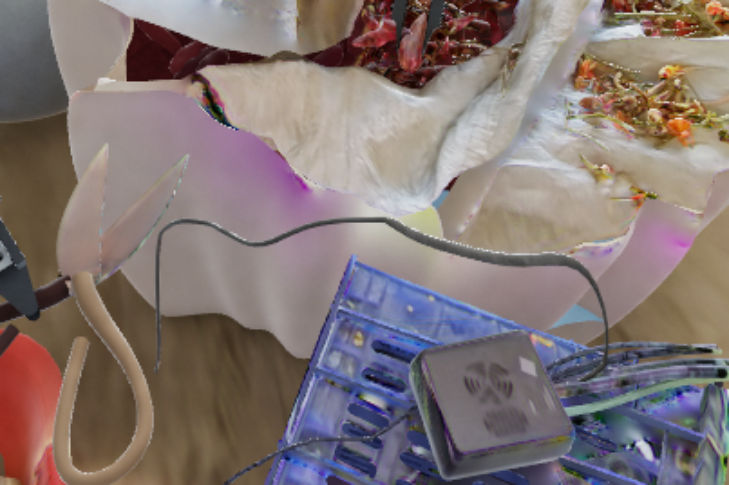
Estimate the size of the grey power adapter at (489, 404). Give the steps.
Physical span: about 8.5 cm
Opposite edges: (421, 419), (554, 390)
Apparent span = sqrt((554 - 421)^2 + (419 - 390)^2) = 136 px
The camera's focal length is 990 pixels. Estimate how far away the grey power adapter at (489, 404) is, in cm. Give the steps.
Depth = focal length * physical span / apparent span = 990 * 8.5 / 136 = 61.9 cm
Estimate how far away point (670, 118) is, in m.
0.823
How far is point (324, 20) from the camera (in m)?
0.942
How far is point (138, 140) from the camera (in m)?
0.839
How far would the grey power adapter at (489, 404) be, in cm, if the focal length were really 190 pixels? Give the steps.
Depth = focal length * physical span / apparent span = 190 * 8.5 / 136 = 11.9 cm
